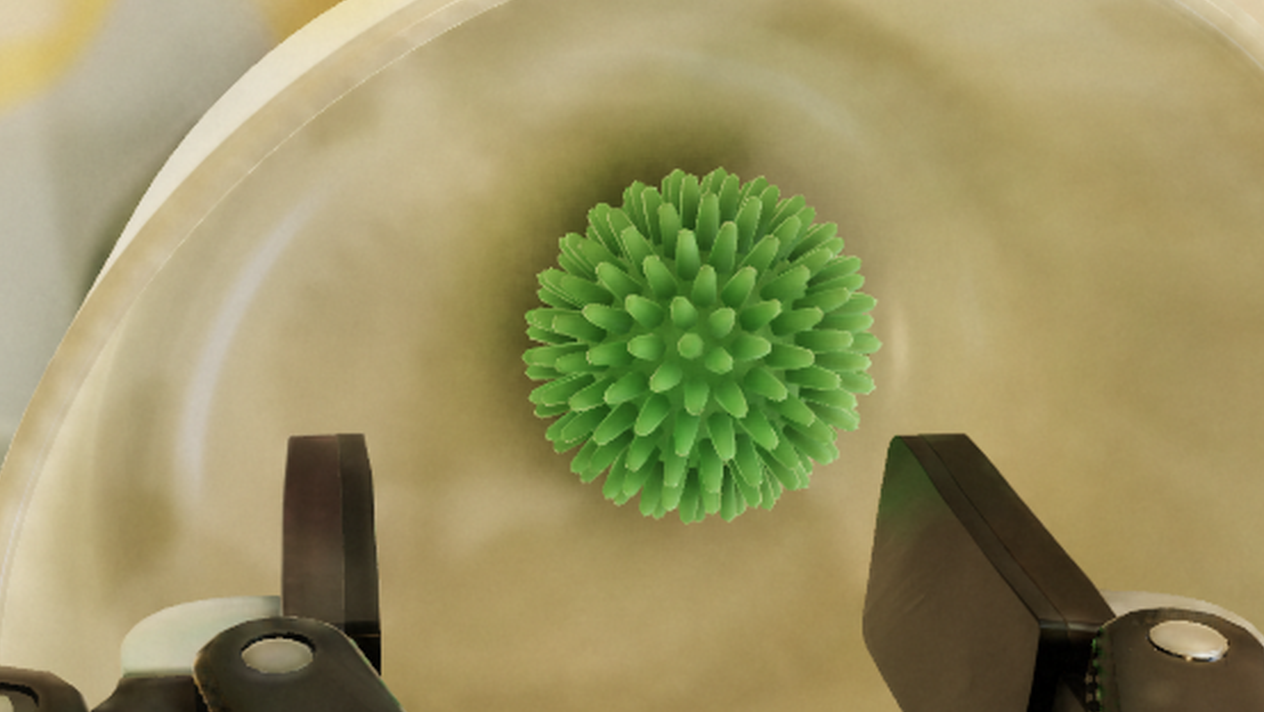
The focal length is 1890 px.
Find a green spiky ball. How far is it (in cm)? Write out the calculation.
Position in the image: (749, 345)
Opposite edges: (574, 472), (823, 223)
Size in pixels = sqrt((823 - 574)^2 + (472 - 223)^2) = 352 px
Real size ≈ 3.8 cm
Distance from the camera = focal length * real size / size in pixels = 1890 * 3.8 / 352 = 20.4 cm
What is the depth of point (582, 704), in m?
0.254
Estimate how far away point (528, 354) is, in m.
0.211
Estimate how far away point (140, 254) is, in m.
0.149
